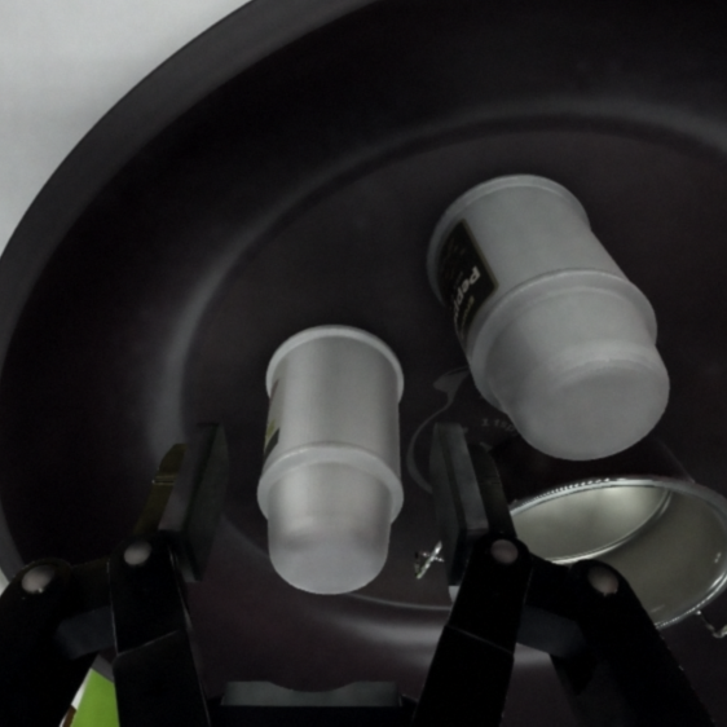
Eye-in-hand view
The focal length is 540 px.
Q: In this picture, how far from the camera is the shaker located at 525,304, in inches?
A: 4.2 inches.
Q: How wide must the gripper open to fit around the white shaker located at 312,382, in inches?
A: 1.4 inches.
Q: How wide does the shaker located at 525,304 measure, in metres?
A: 0.036 metres.
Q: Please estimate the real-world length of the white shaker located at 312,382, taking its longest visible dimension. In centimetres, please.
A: 7.8 centimetres.
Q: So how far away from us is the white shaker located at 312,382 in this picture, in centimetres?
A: 15.2 centimetres.
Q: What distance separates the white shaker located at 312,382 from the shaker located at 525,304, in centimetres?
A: 6.7 centimetres.
